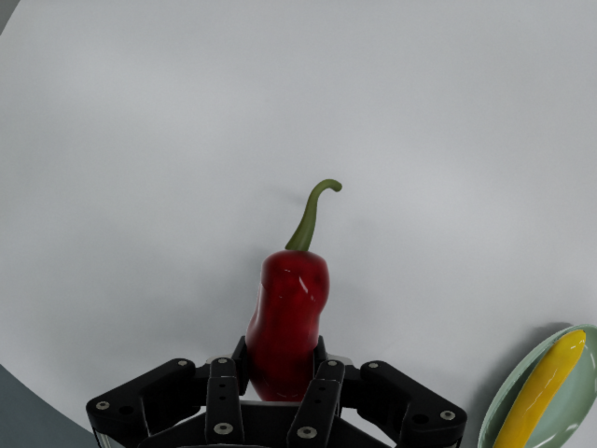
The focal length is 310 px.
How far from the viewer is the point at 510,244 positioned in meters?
0.23

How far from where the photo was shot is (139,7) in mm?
219

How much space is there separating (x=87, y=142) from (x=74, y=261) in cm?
10.8

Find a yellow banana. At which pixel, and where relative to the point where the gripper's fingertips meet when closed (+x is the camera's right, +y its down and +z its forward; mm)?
(540,387), offset (232, 73, 14)

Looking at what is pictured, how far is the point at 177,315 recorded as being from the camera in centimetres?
22.8

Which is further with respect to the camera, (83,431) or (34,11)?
(83,431)

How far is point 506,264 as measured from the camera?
0.744 feet

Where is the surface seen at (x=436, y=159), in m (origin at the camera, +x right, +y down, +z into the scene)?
(0.109, -0.051, 0.224)

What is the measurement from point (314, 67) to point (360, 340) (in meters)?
0.22

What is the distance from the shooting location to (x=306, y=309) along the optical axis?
0.14 m

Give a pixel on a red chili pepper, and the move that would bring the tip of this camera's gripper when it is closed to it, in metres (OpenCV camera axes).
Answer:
[282, 301], offset (0.002, -0.041, -0.036)

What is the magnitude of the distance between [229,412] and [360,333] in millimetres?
161

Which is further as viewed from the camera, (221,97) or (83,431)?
(83,431)

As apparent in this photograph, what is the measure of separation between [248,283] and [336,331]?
7.8 cm

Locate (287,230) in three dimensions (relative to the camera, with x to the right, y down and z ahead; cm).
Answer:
(-0.8, 0.4, 22.6)

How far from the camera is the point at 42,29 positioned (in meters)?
0.22

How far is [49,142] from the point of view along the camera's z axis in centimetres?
22.3

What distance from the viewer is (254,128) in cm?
22.3
